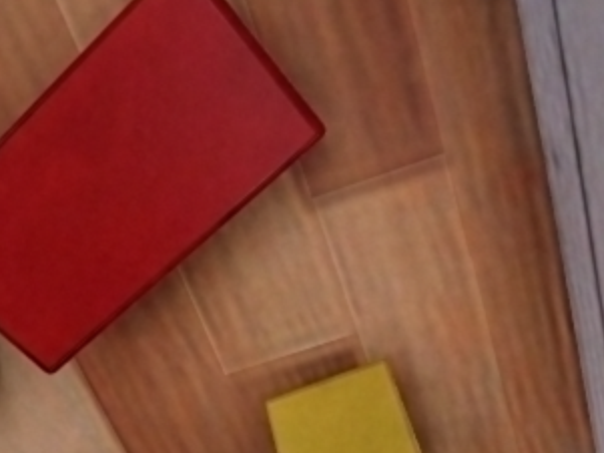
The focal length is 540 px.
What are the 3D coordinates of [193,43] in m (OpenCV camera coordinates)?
(-0.014, -0.024, 0.079)

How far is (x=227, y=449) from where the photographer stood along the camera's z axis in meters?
0.124

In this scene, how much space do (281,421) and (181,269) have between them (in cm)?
4.0

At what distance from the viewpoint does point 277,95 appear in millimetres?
80

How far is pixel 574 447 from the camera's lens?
0.122m

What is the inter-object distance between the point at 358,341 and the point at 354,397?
0.012m

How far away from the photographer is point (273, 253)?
11.5 centimetres

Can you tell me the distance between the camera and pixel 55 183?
3.27 inches

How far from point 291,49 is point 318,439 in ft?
0.256

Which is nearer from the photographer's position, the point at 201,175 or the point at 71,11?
the point at 201,175

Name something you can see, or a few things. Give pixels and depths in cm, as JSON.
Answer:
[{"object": "yellow block", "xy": [346, 423], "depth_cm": 11.2}]

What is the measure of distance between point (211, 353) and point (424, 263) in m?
0.051

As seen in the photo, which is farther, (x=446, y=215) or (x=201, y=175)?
(x=446, y=215)

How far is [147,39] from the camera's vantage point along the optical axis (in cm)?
7.9

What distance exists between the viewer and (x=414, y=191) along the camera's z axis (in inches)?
4.41

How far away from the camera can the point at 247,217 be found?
0.372 feet

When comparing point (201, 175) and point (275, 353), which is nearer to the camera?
point (201, 175)

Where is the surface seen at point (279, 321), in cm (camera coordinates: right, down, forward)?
(-0.5, 2.1, 11.7)
